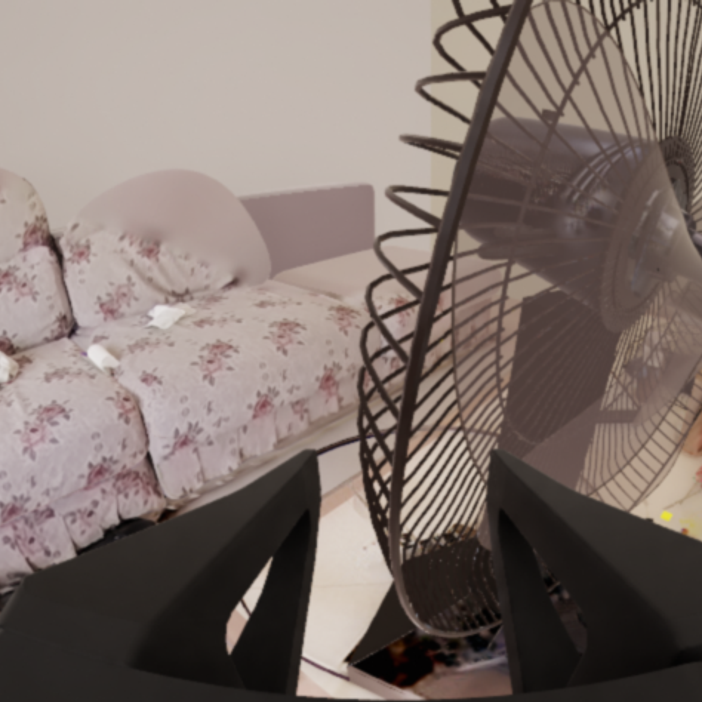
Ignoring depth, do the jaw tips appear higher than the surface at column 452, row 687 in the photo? Yes.
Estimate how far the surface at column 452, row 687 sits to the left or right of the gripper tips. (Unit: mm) Measured sideways from the fingers, the position of the surface at column 452, row 687 is 46 millimeters right.
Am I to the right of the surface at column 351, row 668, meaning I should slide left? yes
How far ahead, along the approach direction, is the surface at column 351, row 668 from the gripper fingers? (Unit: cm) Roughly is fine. For the fingertips to be even with the surface at column 351, row 668, the arm must advance 15 centimeters.
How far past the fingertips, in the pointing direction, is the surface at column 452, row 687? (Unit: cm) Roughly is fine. Looking down the gripper's axis, the fingertips are behind the surface at column 452, row 687 by 13 centimeters.
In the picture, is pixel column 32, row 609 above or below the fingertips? Pixel column 32, row 609 appears below the fingertips in the picture.
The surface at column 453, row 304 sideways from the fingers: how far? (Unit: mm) The left/right gap between the gripper fingers and the surface at column 453, row 304 measures 12 millimeters right.
